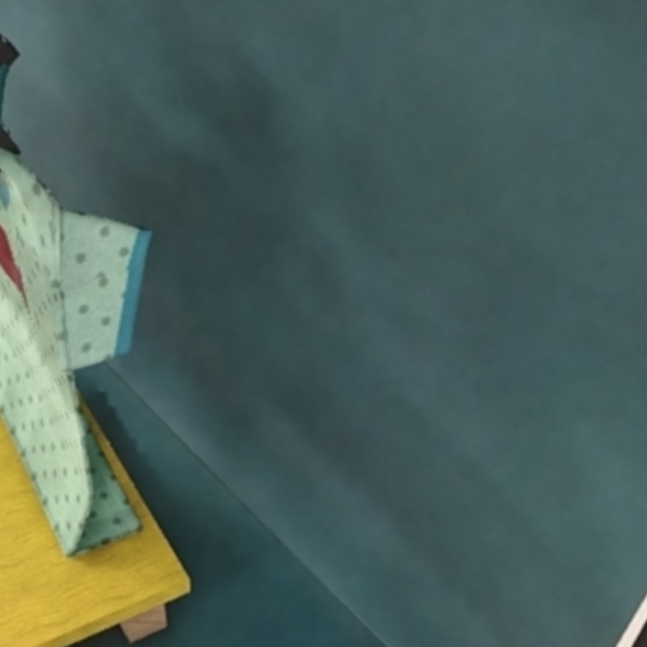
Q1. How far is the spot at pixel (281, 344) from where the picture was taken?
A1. Depth: 916 millimetres.

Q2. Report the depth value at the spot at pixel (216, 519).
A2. Somewhere near 1034 millimetres.

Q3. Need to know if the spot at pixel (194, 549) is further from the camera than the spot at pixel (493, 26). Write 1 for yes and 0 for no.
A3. 1

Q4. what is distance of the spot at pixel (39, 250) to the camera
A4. Roughly 682 millimetres from the viewpoint.

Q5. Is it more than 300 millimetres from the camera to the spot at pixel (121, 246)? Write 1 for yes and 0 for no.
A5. 1

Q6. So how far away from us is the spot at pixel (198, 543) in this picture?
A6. Approximately 1007 millimetres.

